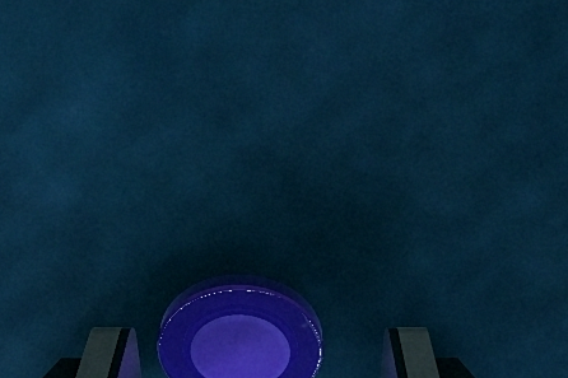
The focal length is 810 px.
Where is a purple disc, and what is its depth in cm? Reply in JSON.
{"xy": [222, 339], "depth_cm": 14.4}
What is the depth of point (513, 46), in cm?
12.1
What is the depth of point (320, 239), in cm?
14.0
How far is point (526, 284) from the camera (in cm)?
14.6
